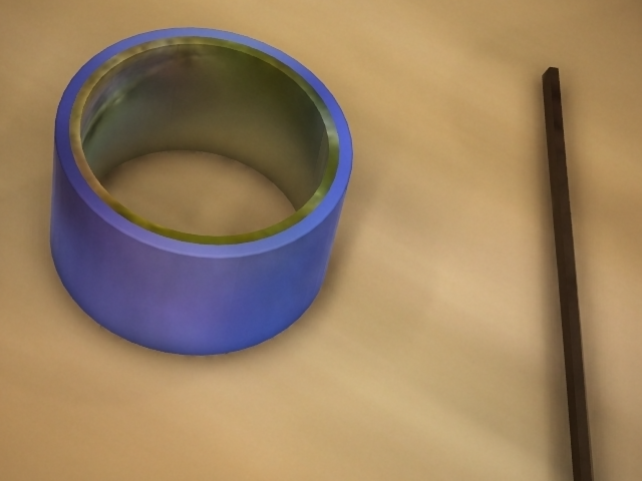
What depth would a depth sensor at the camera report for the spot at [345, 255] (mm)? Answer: 579mm.
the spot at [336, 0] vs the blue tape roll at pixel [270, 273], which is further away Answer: The spot at [336, 0].
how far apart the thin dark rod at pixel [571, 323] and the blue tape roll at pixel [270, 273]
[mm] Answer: 97mm.
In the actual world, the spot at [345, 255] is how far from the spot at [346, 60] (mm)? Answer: 81mm.
